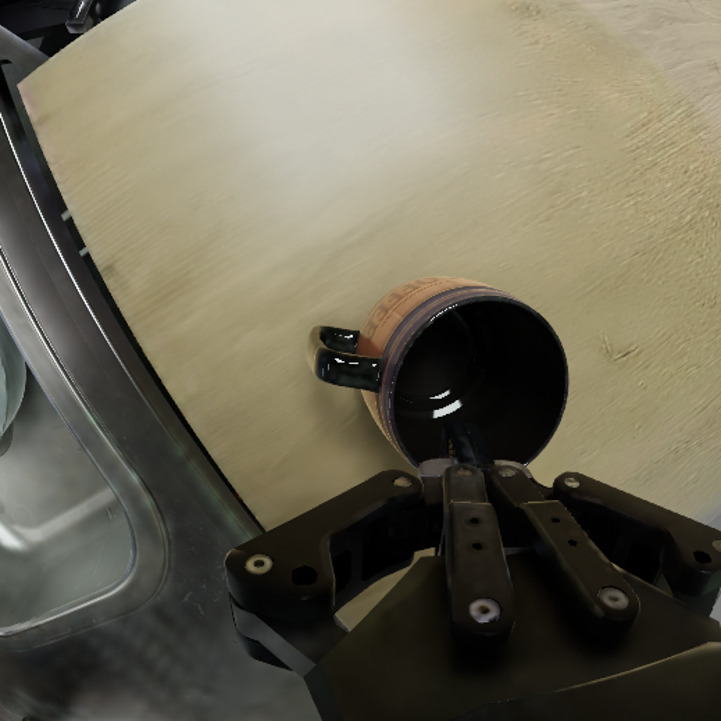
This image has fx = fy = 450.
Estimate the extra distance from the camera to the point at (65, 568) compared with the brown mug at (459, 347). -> Roughly 107 mm.
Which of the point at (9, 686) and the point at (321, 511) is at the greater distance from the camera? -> The point at (9, 686).
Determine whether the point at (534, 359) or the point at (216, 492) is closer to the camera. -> The point at (534, 359), by the look of it.
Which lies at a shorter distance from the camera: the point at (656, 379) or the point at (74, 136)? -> The point at (74, 136) is the nearer one.
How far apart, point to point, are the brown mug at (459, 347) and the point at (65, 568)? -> It comes to 471 mm.
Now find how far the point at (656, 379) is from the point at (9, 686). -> Close to 804 mm.
